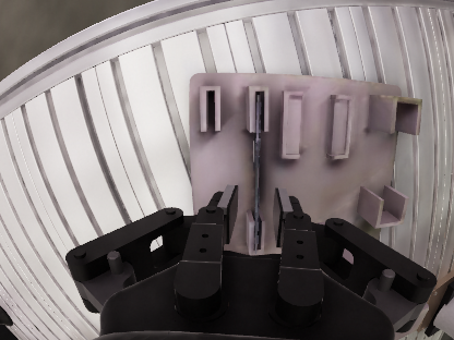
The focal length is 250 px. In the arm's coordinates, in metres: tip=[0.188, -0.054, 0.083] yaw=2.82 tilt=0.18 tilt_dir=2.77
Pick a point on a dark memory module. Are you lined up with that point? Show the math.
Dark memory module: pixel (257, 148)
Where the gripper would land: (244, 172)
Error right in the picture ~ 0.005 m
Error up in the picture ~ 0.028 m
Picture right, in the arm's axes = (cos(yaw), sin(yaw)) = (cos(2.82), sin(2.82)) = (-0.949, 0.316)
Picture up, in the arm's axes = (-sin(yaw), cos(yaw)) = (-0.316, -0.949)
Move = error right * picture right + error up * picture up = 0.005 * (-0.949, 0.316) + 0.028 * (-0.316, -0.949) = (-0.014, -0.025) m
Goal = tip + move = (0.188, -0.054) + (-0.014, -0.025) = (0.174, -0.079) m
Length of the move = sqrt((-0.014)**2 + (-0.025)**2) = 0.029 m
Lined up (within 0.02 m)? 0.029 >= 0.02, so no
